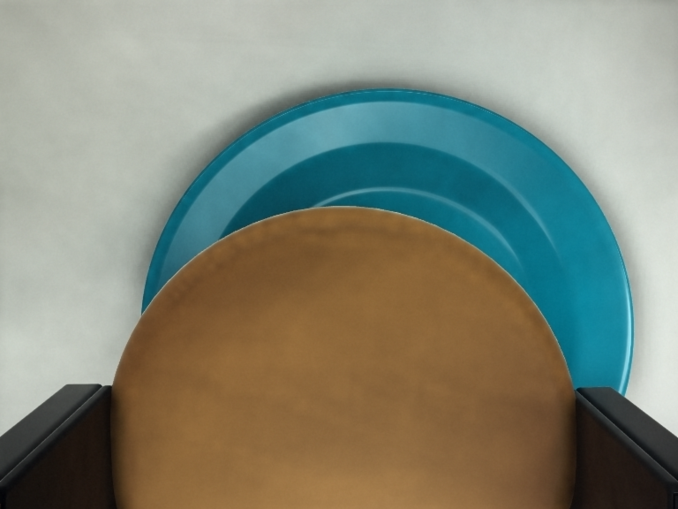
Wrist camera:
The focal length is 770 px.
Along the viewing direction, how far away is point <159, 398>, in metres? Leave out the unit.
0.104

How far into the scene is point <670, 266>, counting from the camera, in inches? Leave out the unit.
6.4

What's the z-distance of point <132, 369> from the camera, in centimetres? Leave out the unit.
10.4

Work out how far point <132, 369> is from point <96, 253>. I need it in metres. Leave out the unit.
0.069

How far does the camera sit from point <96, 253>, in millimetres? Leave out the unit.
166

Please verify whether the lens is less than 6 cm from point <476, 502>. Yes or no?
No

